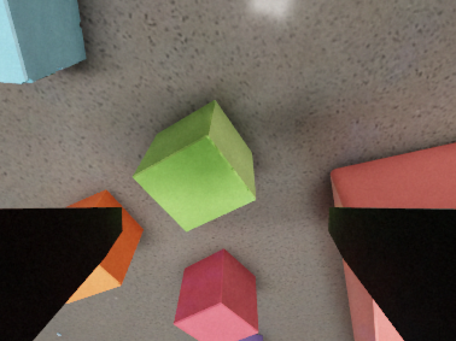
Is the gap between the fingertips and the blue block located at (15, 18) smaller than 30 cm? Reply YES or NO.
YES

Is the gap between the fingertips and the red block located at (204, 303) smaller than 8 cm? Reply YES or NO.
NO

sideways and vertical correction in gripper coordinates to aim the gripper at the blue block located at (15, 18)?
9.6 cm left, then 8.4 cm up

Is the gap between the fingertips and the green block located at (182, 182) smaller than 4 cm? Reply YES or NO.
NO

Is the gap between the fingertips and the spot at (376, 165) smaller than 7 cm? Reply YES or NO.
NO

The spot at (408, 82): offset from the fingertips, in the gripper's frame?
12.7 cm right, then 6.2 cm up, then 8.8 cm forward

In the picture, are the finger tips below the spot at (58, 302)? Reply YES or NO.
NO

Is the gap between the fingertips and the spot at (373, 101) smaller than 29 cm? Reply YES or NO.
YES

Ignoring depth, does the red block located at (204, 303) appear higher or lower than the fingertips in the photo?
lower

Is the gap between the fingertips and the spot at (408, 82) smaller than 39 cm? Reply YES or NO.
YES

